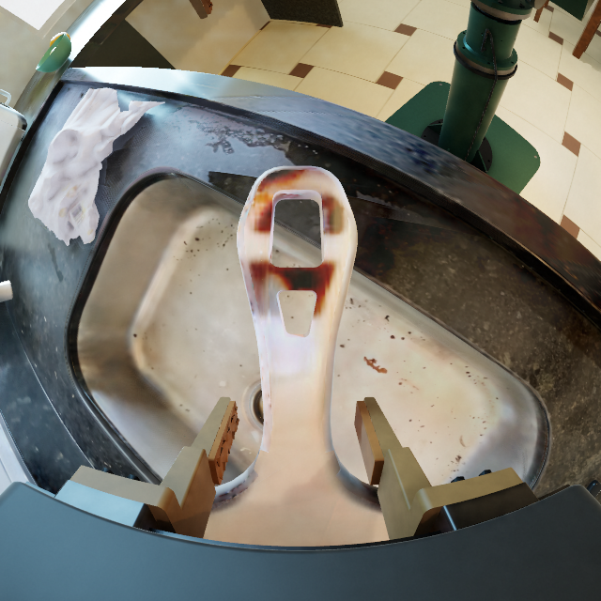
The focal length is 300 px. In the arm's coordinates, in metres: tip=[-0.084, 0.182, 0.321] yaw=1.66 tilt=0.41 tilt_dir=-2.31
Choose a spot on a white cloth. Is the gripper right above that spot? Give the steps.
White cloth: pixel (61, 212)
Where the gripper would land: (359, 347)
Error right in the image ≈ -0.368 m
Error up in the image ≈ 0.177 m
Image right, in the arm's axes = (cos(yaw), sin(yaw)) = (cos(1.66), sin(1.66)) = (-0.089, 0.996)
Image up, in the arm's axes = (-sin(yaw), cos(yaw)) = (-0.996, -0.089)
Move = error right * image right + error up * image up = -0.368 * (-0.089, 0.996) + 0.177 * (-0.996, -0.089) = (-0.144, -0.382) m
Goal = tip + move = (-0.084, 0.182) + (-0.144, -0.382) = (-0.228, -0.200) m
Distance to move = sqrt((-0.144)^2 + (-0.382)^2) = 0.408 m
Lined up (within 0.02 m)? 0.408 >= 0.02, so no
